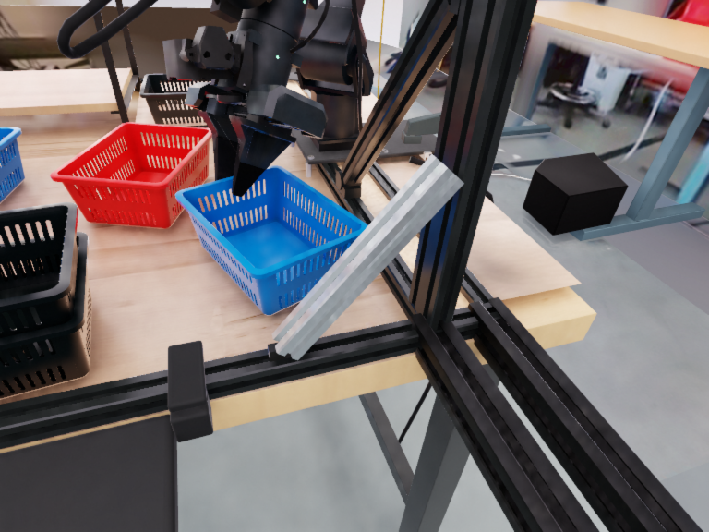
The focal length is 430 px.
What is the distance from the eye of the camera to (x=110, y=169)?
505mm

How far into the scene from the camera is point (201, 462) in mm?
1025

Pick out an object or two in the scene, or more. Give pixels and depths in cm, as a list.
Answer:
- red basket (142, 188): 42.5 cm
- wooden shelf (75, 95): 66.3 cm
- black basket (153, 102): 64.2 cm

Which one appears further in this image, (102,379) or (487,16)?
(102,379)

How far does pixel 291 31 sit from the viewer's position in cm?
40.0

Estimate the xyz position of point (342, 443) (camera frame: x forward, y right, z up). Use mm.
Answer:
(1081, -31, -443)

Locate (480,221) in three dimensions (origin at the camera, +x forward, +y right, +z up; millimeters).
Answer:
(493, 143, 51)

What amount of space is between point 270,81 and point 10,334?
286mm

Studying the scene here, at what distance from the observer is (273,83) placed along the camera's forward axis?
0.404m

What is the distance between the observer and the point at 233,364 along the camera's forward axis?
12.12 inches

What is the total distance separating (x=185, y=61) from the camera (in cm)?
35.6

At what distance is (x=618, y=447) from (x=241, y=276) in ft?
0.966

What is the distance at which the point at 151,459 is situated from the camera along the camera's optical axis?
0.841ft

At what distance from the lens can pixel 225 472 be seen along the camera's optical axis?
100.9 cm

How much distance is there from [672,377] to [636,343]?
0.141 m

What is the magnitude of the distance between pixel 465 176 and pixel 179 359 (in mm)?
223

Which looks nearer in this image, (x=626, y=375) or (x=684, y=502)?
(x=684, y=502)

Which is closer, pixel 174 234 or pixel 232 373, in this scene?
pixel 232 373
